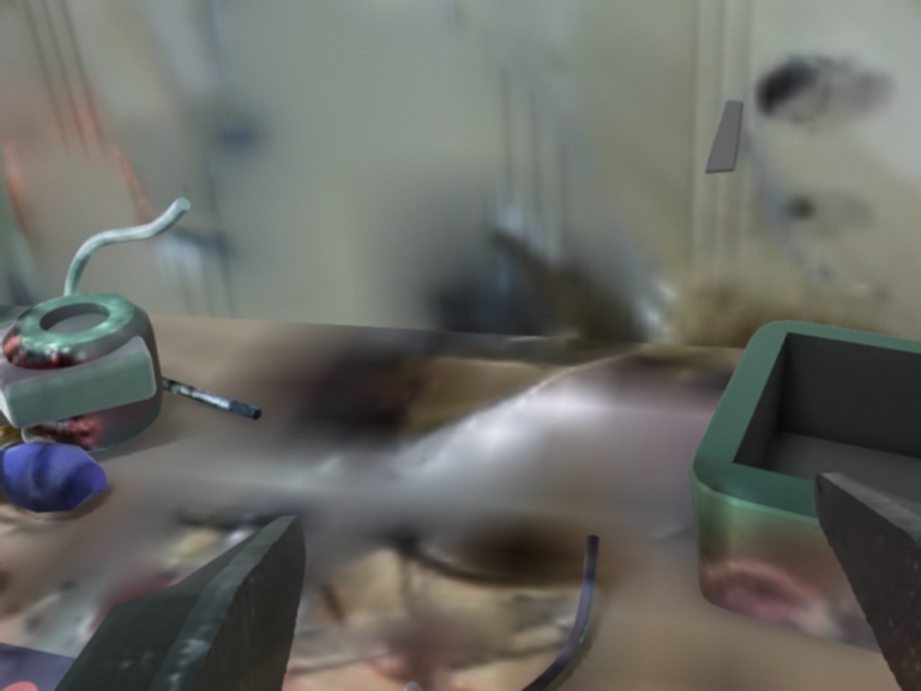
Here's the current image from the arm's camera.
Prompt: you need to point at pixel (738, 524) - up or down in your camera picture?
Response: Down in the wrist-cam view.

Prompt: Euclidean distance, fingertips → pixel (82, 421)?
Response: I estimate 37.8 cm.

Prompt: How far in the gripper's pointing direction does the motor stator seen at (89, 356) lie beyond the fingertips?
Response: Roughly 30.3 cm ahead of the tips.

